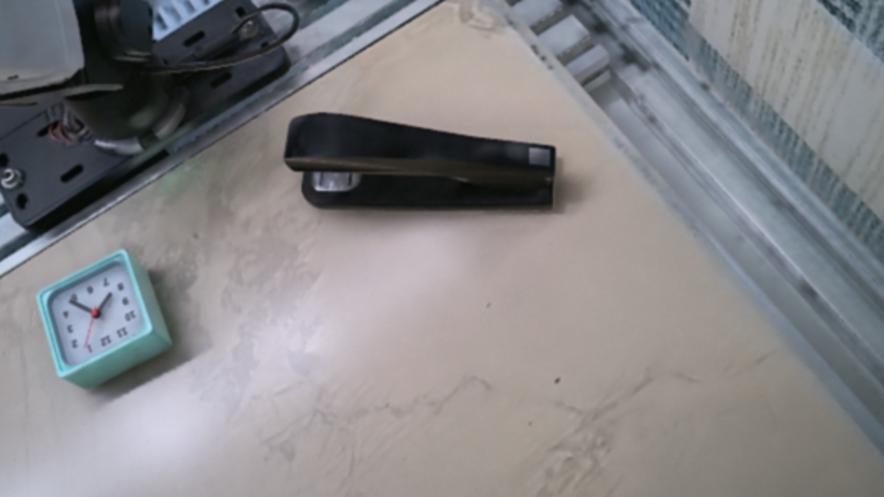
Give me the width of the mint green alarm clock, please. (in inches)
2.5
What's the depth to the mint green alarm clock in inches?
21.8
How far is the black stapler located at (337, 157) located from the mint green alarm clock located at (121, 320) in inches?
6.0
Can you estimate how long the black stapler is in inches?
6.0
